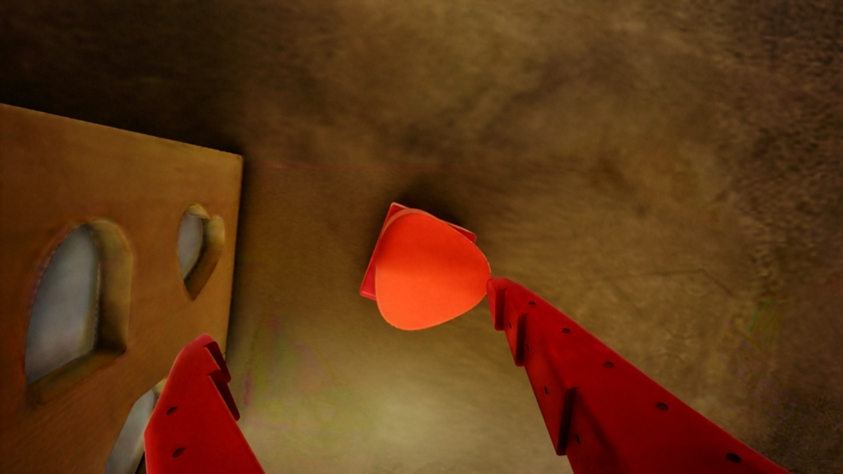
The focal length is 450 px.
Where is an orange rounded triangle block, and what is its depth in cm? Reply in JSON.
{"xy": [407, 282], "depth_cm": 14.0}
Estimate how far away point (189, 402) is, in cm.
7.5
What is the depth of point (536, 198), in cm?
21.4
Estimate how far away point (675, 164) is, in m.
0.22
